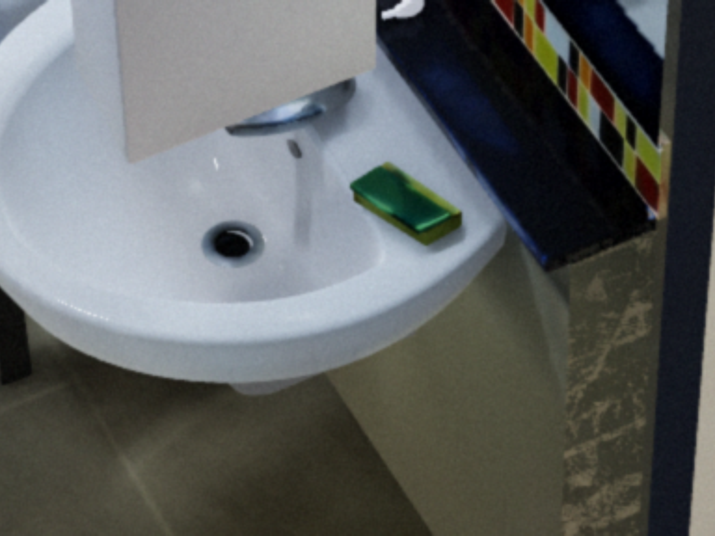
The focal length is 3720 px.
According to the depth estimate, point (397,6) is 3.93 metres from the camera.
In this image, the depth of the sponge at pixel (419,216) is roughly 3.81 metres.
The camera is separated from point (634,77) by 3.66 metres.
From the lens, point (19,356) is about 4.67 metres away.
